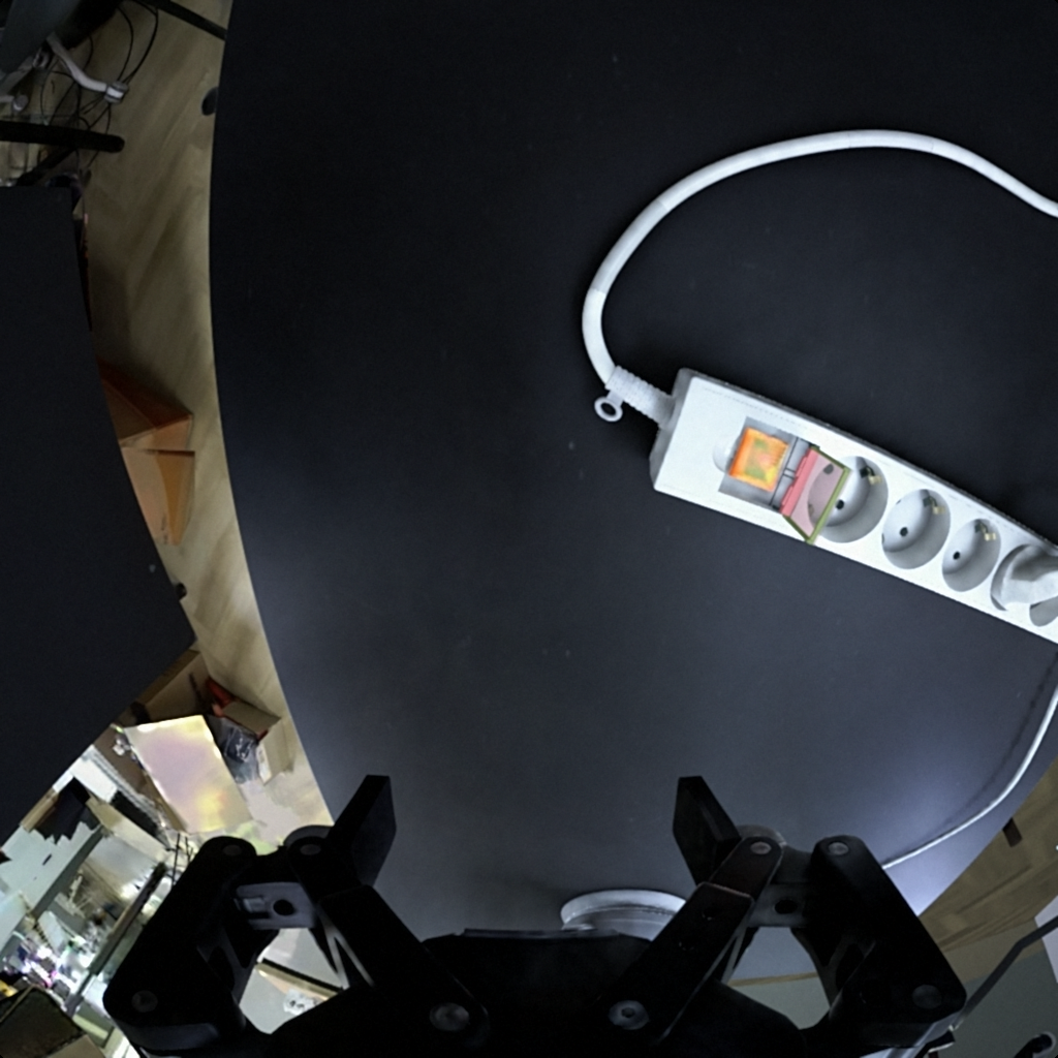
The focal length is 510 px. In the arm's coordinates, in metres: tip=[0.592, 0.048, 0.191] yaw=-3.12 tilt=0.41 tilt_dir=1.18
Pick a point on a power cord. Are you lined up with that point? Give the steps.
Power cord: at (992, 803)
Where the gripper would land: (574, 586)
Offset right in the image ≈ 0.386 m
Offset up in the image ≈ -0.191 m
Image right, in the arm's axes = (cos(yaw), sin(yaw)) = (cos(-3.12), sin(-3.12)) = (-1.000, -0.022)
Image up, in the arm's axes = (-sin(yaw), cos(yaw)) = (0.022, -1.000)
Move = offset right * image right + offset up * image up = 0.386 * (-1.000, -0.022) + (-0.191) * (0.022, -1.000) = (-0.390, 0.183) m
Goal = tip + move = (0.592, 0.048) + (-0.390, 0.183) = (0.202, 0.231) m
Length of the move = sqrt((-0.390)^2 + 0.183^2) = 0.431 m
Lined up (within 0.02 m)? 0.431 >= 0.02, so no
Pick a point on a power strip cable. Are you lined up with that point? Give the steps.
Power strip cable: at (708, 174)
Where the gripper would land: (574, 586)
Offset right in the image ≈ 0.054 m
Offset up in the image ≈ 0.206 m
Image right, in the arm's axes = (cos(yaw), sin(yaw)) = (cos(-3.12), sin(-3.12)) = (-1.000, -0.022)
Image up, in the arm's axes = (-sin(yaw), cos(yaw)) = (0.022, -1.000)
Move = offset right * image right + offset up * image up = 0.054 * (-1.000, -0.022) + 0.206 * (0.022, -1.000) = (-0.049, -0.207) m
Goal = tip + move = (0.592, 0.048) + (-0.049, -0.207) = (0.543, -0.159) m
Length of the move = sqrt((-0.049)^2 + (-0.207)^2) = 0.213 m
Lined up (within 0.02 m)? 0.213 >= 0.02, so no
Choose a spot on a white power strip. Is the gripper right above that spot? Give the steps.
White power strip: at (958, 537)
Where the gripper would land: (574, 586)
Offset right in the image ≈ 0.201 m
Offset up in the image ≈ 0.053 m
Image right, in the arm's axes = (cos(yaw), sin(yaw)) = (cos(-3.12), sin(-3.12)) = (-1.000, -0.022)
Image up, in the arm's axes = (-sin(yaw), cos(yaw)) = (0.022, -1.000)
Move = offset right * image right + offset up * image up = 0.201 * (-1.000, -0.022) + 0.053 * (0.022, -1.000) = (-0.200, -0.057) m
Goal = tip + move = (0.592, 0.048) + (-0.200, -0.057) = (0.392, -0.009) m
Length of the move = sqrt((-0.200)^2 + (-0.057)^2) = 0.208 m
Lined up (within 0.02 m)? 0.208 >= 0.02, so no
